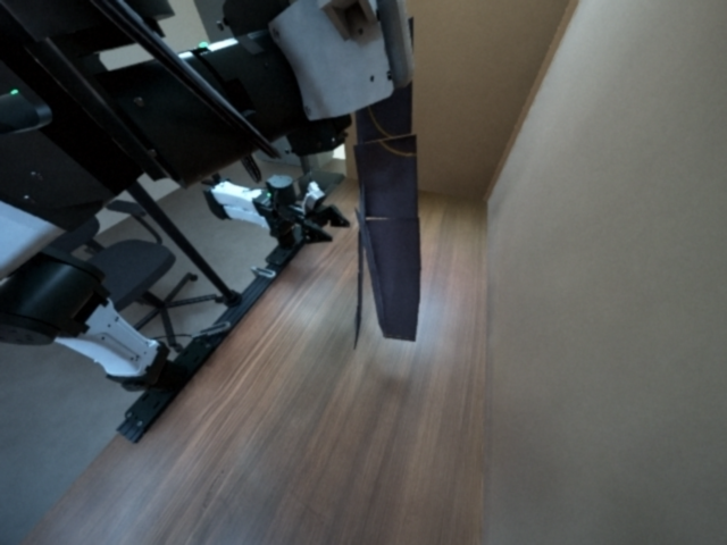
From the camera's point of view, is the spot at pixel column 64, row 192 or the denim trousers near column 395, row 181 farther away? The denim trousers near column 395, row 181.
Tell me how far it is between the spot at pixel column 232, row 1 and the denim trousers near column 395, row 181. 178 millimetres.
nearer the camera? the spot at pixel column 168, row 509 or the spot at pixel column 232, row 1 The spot at pixel column 232, row 1.
